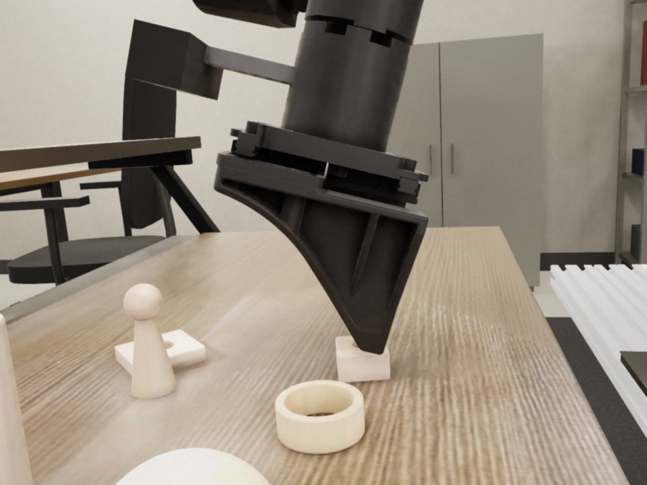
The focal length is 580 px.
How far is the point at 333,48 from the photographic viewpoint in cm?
27.2

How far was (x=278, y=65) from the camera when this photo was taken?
29.0 centimetres

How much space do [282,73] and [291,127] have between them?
29mm

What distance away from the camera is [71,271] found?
5.909ft

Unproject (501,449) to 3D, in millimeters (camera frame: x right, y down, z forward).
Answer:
(75, 87, 243)

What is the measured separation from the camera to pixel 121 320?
0.448 meters

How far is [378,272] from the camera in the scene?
28.9cm

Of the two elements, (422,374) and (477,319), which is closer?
(422,374)

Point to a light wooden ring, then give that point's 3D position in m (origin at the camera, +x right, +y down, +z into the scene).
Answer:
(333, 394), at (0.005, 0.074, 0.279)

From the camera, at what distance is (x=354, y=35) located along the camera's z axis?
27.0 centimetres

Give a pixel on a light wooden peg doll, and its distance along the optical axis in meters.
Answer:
(139, 306), 0.302 meters

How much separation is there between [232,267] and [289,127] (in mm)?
330

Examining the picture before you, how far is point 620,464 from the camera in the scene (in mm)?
1410

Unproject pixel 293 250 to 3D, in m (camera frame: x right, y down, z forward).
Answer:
(-0.035, 0.009, 0.663)

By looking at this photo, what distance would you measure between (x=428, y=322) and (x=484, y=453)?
0.163 meters

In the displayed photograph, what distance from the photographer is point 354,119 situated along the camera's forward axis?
0.278 m

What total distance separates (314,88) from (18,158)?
0.937 ft

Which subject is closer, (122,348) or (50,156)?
(122,348)

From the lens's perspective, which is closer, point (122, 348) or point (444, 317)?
point (122, 348)
